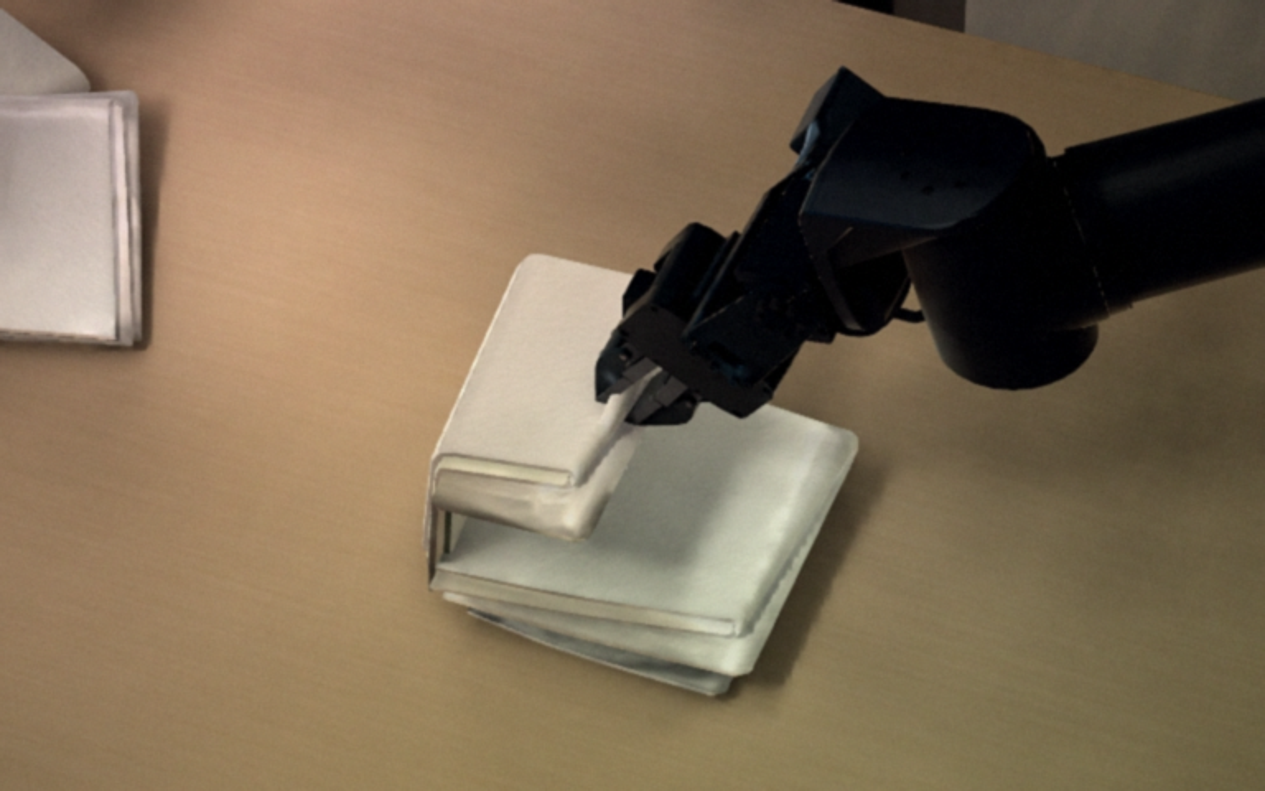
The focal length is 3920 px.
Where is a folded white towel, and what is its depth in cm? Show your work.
Pixel: (550, 440)
Edges: (456, 400), (622, 473)
Span in pixels = √((622 − 456)² + (473 − 400)²) = 181 px
True span ≈ 9.7 cm
Depth = focal length × true span ÷ span in pixels = 3920 × 9.7 ÷ 181 = 210.1 cm
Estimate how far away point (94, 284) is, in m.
2.191
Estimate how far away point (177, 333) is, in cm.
219.7
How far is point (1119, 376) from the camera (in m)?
2.157
